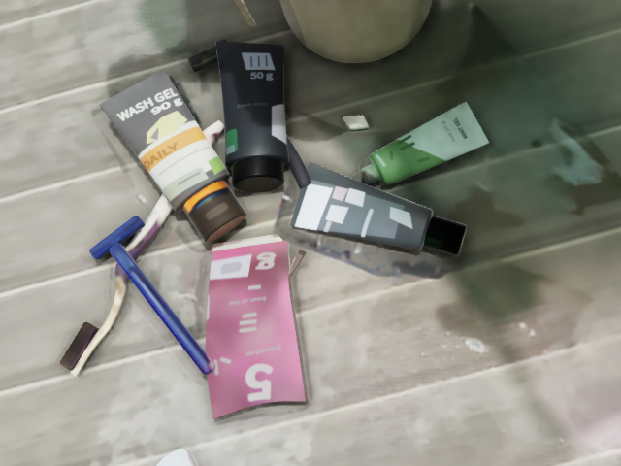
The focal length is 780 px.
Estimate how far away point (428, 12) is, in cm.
52.9
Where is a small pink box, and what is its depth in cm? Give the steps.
Location: (258, 351)
Endpoints: (255, 237), (257, 405)
Apparent span = sqrt((257 - 255)^2 + (405 - 237)^2) = 168 px
Physical span: about 10.8 cm
Depth = focal length * physical span / apparent span = 780 * 10.8 / 168 = 50.1 cm
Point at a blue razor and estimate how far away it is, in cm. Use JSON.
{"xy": [143, 286], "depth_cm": 49.7}
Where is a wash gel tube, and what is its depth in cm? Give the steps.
Location: (162, 130)
Endpoints: (138, 159), (195, 120)
Apparent span = sqrt((195 - 138)^2 + (159 - 120)^2) = 69 px
Physical span: about 4.4 cm
Depth = focal length * physical span / apparent span = 780 * 4.4 / 69 = 49.7 cm
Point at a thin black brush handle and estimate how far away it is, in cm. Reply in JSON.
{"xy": [295, 160], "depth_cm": 51.6}
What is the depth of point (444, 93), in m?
0.525
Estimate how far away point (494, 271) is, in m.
0.496
